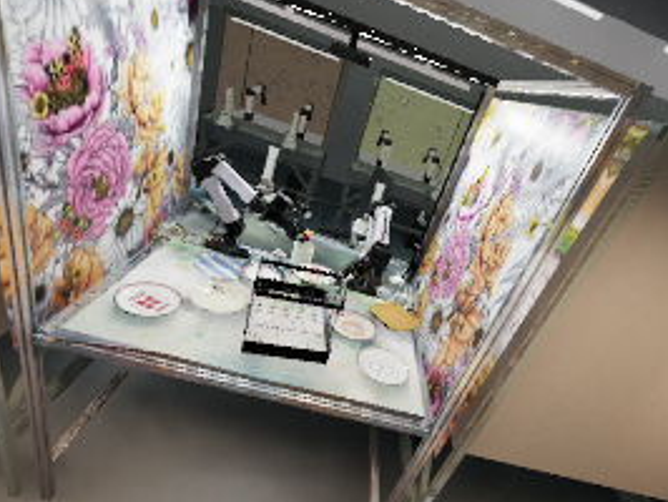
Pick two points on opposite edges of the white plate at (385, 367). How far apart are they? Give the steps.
True span ≈ 19.9 cm
Opposite edges: (359, 353), (409, 378)
Apparent span = √((409 − 359)² + (378 − 353)²) = 56 px
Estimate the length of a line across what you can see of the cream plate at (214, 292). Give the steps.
True span ≈ 20.3 cm
Opposite edges: (188, 297), (247, 297)
Apparent span = 247 − 188 = 59 px
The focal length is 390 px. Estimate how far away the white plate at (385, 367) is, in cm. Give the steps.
Distance from the camera = focal length × true span ÷ apparent span = 390 × 19.9 ÷ 56 = 138.6 cm
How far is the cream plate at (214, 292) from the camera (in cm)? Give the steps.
Distance from the camera = focal length × true span ÷ apparent span = 390 × 20.3 ÷ 59 = 134.2 cm
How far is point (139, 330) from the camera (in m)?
1.17
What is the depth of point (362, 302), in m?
1.76
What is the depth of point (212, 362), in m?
1.15
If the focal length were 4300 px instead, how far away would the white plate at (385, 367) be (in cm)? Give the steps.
Distance from the camera = focal length × true span ÷ apparent span = 4300 × 19.9 ÷ 56 = 1528.0 cm
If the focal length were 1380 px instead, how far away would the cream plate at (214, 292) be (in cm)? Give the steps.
Distance from the camera = focal length × true span ÷ apparent span = 1380 × 20.3 ÷ 59 = 474.8 cm
